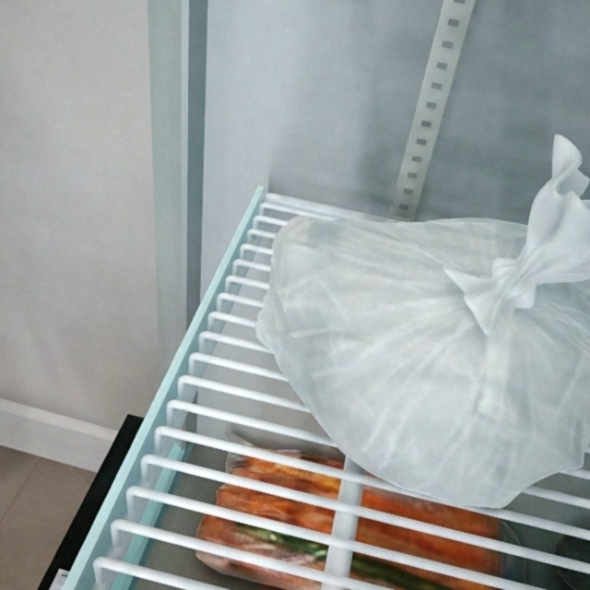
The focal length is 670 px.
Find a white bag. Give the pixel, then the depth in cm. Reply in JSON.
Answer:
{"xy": [461, 372], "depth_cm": 26.1}

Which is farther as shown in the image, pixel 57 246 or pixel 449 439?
pixel 57 246

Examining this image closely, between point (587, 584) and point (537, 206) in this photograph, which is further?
point (587, 584)

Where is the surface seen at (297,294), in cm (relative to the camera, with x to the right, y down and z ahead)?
(0.1, 0.0, 30.2)

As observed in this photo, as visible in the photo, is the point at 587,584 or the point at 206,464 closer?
the point at 587,584

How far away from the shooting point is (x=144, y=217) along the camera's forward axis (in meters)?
0.83

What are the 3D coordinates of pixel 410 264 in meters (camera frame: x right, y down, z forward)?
(0.050, -0.013, 0.291)

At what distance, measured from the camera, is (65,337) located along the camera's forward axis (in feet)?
3.34

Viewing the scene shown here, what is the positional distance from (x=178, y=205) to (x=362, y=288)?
0.23 meters

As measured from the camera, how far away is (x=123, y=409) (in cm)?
110.3

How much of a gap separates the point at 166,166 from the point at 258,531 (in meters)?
0.32

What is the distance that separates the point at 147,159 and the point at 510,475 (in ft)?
2.00

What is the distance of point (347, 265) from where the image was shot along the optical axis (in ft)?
0.96

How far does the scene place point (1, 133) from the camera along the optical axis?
79.8cm

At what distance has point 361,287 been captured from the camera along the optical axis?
0.941 feet

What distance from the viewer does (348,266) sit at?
292 mm

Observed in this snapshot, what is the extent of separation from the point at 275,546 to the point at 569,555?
0.27m

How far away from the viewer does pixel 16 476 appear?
1.18 metres
